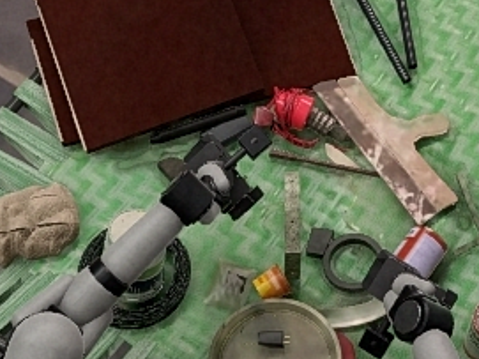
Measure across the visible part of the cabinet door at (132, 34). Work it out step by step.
Actual size ≈ 34.4 cm
Edges: (54, 61), (231, 2)
Size in pixels = √((231 − 54)² + (61 − 2)²) = 187 px
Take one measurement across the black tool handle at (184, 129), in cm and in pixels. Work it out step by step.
Actual size ≈ 18.3 cm
Edges: (150, 142), (245, 109)
Size in pixels = √((245 − 150)² + (142 − 109)²) = 101 px
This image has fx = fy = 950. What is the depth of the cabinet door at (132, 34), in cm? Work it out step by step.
Depth = focal length × actual size ÷ size in pixels = 950 × 34.4 ÷ 187 = 174.8 cm
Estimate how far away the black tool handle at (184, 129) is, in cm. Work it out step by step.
Depth = focal length × actual size ÷ size in pixels = 950 × 18.3 ÷ 101 = 172.1 cm
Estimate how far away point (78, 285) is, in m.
1.36
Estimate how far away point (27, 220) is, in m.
1.60
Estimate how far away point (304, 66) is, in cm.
179.7
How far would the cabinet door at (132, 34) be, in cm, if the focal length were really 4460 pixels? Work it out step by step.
Depth = focal length × actual size ÷ size in pixels = 4460 × 34.4 ÷ 187 = 820.4 cm
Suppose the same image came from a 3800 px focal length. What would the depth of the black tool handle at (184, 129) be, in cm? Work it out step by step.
Depth = focal length × actual size ÷ size in pixels = 3800 × 18.3 ÷ 101 = 688.5 cm
